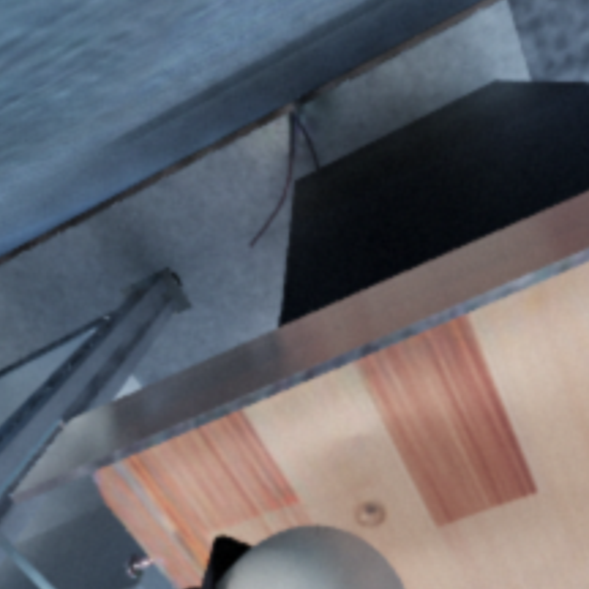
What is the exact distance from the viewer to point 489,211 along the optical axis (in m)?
0.28

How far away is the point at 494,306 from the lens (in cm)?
12.9

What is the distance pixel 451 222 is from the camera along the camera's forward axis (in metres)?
0.29

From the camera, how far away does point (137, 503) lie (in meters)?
0.15

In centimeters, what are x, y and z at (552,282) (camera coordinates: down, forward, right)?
(-0.2, 12.6, 6.1)

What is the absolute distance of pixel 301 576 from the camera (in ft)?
0.29

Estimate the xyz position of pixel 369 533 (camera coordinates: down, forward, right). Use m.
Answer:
(0.071, 0.151, 0.022)

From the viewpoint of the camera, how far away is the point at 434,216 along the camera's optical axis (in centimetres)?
31.5

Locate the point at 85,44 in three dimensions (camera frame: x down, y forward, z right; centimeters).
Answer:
(-2.5, 6.0, -2.1)

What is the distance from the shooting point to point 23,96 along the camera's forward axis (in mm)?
67

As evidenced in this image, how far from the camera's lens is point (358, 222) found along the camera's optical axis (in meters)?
0.38

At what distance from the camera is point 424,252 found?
0.900 ft
